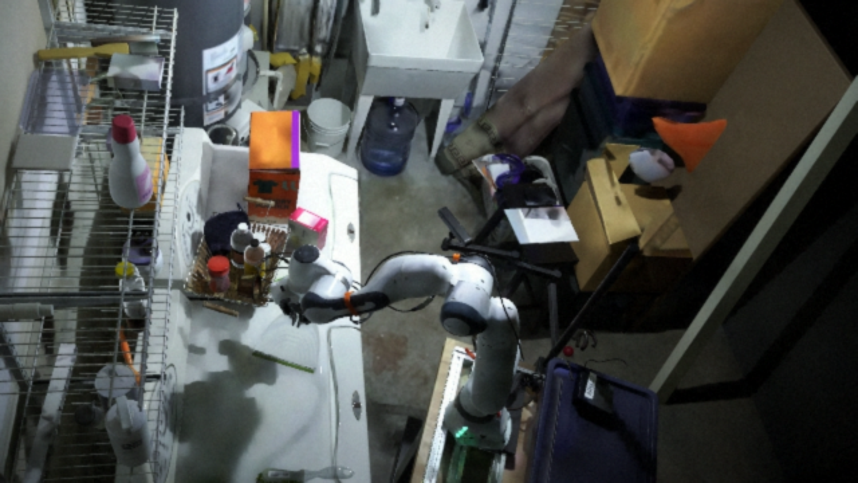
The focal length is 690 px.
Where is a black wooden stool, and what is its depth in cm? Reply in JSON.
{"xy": [514, 199], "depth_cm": 316.8}
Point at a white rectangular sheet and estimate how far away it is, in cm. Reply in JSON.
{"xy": [527, 231], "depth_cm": 306.0}
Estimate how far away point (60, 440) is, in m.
2.08
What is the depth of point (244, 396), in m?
2.08
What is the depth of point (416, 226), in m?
3.82
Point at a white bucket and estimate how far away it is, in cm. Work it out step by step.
Pixel: (329, 144)
Edges: (307, 121), (347, 132)
Size in the image = sqrt((347 - 307)**2 + (132 - 121)**2) = 41 px
Actual size ~ 22.3 cm
Distance = focal length * actual size / size in the image = 690 * 22.3 / 41 = 375.3 cm
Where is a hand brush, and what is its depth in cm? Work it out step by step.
Pixel: (283, 475)
Edges: (257, 476), (353, 472)
Size in the image = sqrt((353 - 257)**2 + (476 - 472)**2) = 96 px
Actual size ~ 26.5 cm
Distance = focal length * actual size / size in the image = 690 * 26.5 / 96 = 190.5 cm
